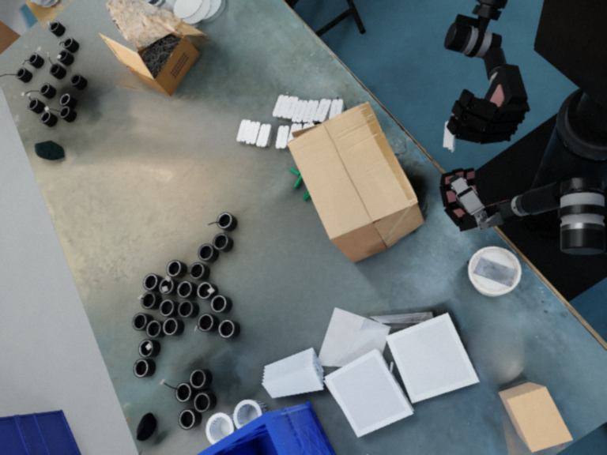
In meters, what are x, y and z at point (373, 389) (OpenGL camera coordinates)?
(0.183, -0.423, -1.154)

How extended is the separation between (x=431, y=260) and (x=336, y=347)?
1.203 ft

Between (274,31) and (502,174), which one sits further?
(274,31)

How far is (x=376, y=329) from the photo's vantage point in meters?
1.241

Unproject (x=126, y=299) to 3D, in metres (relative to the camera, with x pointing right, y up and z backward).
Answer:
(-0.626, -0.255, -1.554)

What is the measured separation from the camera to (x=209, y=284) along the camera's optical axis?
141.3 cm

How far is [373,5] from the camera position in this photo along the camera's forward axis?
246.6cm

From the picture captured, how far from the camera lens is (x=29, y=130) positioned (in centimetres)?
198.7

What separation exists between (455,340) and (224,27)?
145.1 centimetres

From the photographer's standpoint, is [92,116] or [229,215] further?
[92,116]

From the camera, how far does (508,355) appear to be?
3.668 feet

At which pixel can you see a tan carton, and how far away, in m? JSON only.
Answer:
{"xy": [535, 417], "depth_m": 0.861}

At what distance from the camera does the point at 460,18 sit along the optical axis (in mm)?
1156

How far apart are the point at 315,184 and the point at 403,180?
0.221m

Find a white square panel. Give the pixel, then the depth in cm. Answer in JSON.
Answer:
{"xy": [427, 369], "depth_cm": 115.2}

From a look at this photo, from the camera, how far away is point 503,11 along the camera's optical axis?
219.7cm

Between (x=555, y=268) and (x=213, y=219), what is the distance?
114.4cm

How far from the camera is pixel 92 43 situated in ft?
6.602

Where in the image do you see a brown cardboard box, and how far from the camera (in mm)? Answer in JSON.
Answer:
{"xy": [354, 182], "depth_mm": 1093}

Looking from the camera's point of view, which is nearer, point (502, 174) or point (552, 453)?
point (552, 453)
